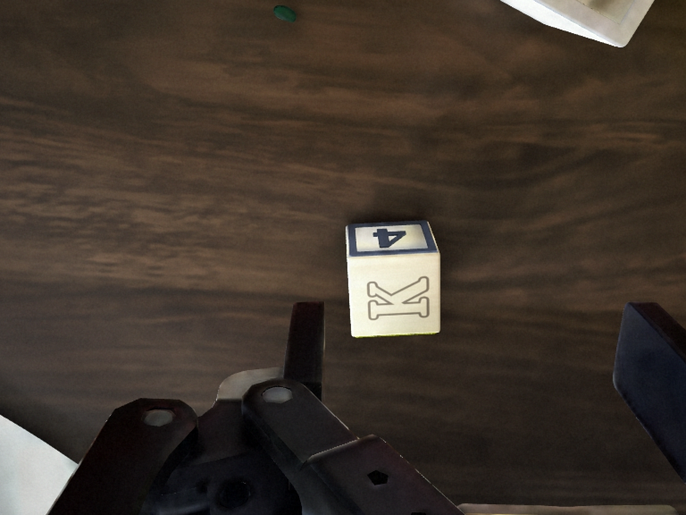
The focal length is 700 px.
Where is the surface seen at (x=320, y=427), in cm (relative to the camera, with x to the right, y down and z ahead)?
(-0.3, 2.6, 10.7)

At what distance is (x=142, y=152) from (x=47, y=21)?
4.9 centimetres

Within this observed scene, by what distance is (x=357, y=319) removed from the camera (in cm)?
22.9

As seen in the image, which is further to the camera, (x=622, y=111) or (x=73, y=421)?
(x=73, y=421)

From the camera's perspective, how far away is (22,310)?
257mm

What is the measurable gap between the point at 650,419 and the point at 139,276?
0.576 ft

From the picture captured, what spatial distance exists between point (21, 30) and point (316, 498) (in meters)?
0.189

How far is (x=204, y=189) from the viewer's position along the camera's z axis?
241mm

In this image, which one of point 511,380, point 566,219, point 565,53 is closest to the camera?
point 565,53

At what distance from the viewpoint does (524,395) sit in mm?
277

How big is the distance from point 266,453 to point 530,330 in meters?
0.174

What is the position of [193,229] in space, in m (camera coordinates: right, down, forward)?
(-0.053, -0.010, 0.246)

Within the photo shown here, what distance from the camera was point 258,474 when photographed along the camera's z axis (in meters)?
0.113

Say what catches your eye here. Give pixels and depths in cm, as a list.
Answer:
- cream wooden cube [385, 275]: 22.3 cm

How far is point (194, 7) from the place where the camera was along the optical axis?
0.715 ft

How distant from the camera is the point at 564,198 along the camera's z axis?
9.67 inches

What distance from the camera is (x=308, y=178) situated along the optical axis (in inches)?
9.46

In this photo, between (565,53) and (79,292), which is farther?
(79,292)
